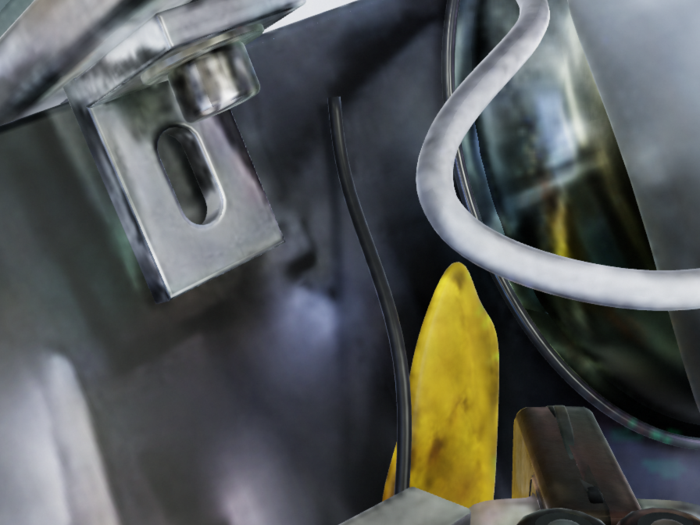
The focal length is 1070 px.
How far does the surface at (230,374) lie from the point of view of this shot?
About 176 millimetres.
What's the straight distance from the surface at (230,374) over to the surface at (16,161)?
About 47 millimetres.
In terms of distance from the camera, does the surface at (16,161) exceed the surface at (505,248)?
Yep.
